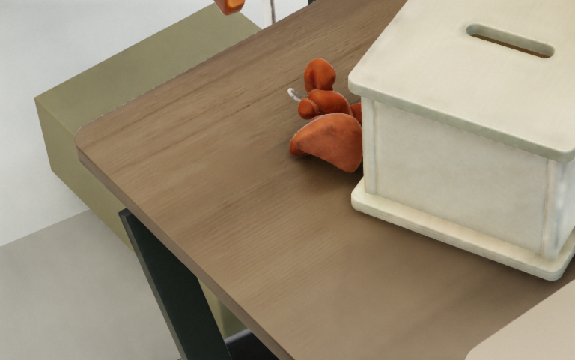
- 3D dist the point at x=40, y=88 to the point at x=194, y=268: 127.5 cm
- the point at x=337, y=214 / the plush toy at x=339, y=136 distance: 5.1 cm
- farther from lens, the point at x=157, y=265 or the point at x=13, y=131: the point at x=13, y=131
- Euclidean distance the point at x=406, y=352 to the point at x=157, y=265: 21.9 cm
